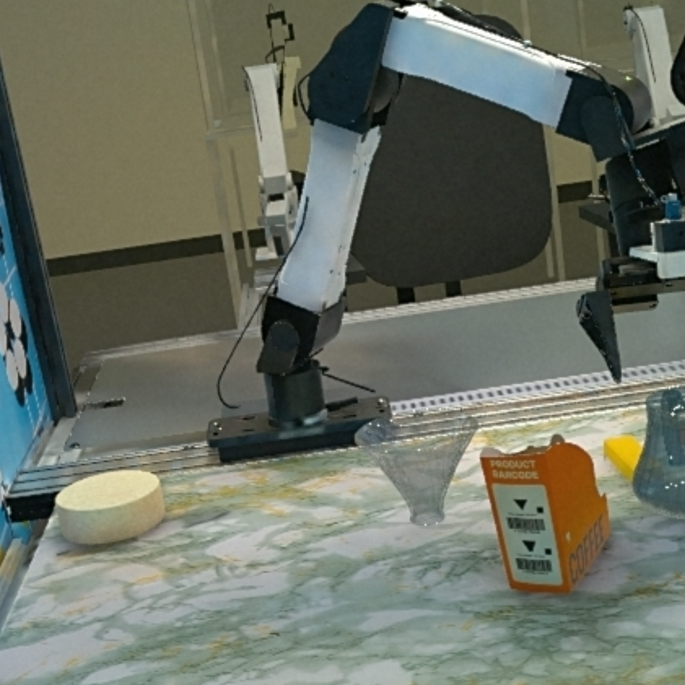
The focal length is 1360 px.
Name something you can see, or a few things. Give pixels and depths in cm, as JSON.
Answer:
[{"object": "orange coffee filter box", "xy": [552, 531], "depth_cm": 103.7}, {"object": "clear ribbed dripper", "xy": [404, 456], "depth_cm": 115.7}]

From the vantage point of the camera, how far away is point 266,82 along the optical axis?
2.086 m

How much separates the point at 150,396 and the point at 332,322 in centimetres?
39.0

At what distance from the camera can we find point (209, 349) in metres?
1.908

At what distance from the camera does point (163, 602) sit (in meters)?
1.135

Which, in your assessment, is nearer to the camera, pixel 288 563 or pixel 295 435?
pixel 288 563

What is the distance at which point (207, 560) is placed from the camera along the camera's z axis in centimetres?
120.7

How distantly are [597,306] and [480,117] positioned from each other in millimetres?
1827

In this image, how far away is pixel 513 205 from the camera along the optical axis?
9.719ft

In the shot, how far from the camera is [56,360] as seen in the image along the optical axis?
1.677 metres

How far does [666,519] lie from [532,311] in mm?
730

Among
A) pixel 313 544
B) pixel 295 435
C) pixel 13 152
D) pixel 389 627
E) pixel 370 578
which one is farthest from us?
pixel 13 152

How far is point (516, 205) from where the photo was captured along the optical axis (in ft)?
9.722

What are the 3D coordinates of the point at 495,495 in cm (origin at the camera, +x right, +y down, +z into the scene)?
(11.8, 11.8, 104.8)

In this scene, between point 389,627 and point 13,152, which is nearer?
point 389,627

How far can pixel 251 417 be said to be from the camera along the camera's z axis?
149.4cm

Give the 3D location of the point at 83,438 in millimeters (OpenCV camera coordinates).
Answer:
(-304, 113, 1591)

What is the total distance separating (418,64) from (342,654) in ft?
1.826
